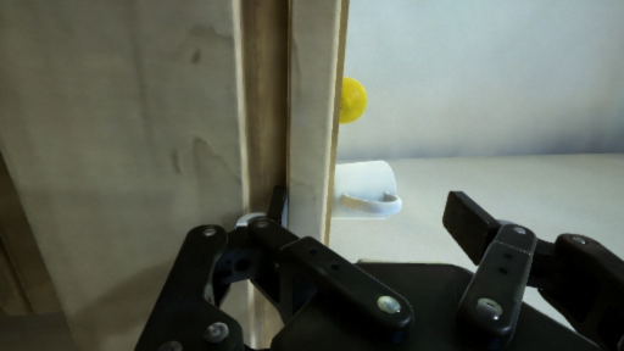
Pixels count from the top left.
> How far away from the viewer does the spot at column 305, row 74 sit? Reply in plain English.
I'd say 12.7 centimetres.
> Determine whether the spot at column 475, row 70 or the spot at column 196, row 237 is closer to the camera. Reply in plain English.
The spot at column 196, row 237 is the nearer one.
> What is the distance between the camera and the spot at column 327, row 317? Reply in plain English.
Around 7.4 centimetres.
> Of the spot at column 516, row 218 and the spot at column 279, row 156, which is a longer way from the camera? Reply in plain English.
I'd go with the spot at column 516, row 218.
